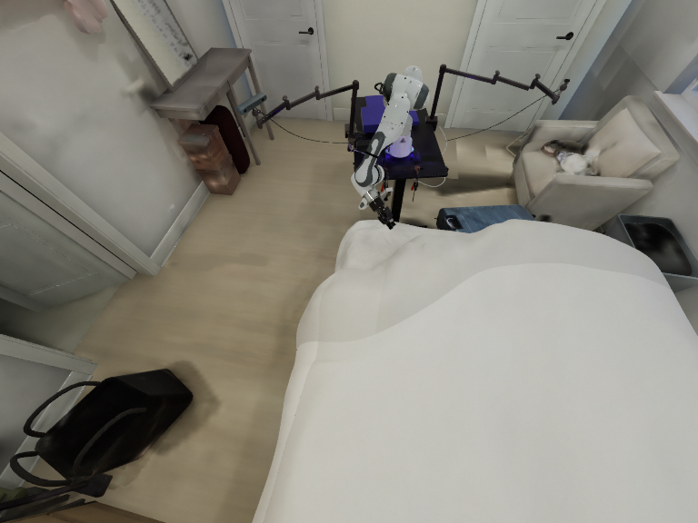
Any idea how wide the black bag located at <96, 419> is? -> 0.48m
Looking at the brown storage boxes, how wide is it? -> 0.34m
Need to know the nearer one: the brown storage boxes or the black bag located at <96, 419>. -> the black bag
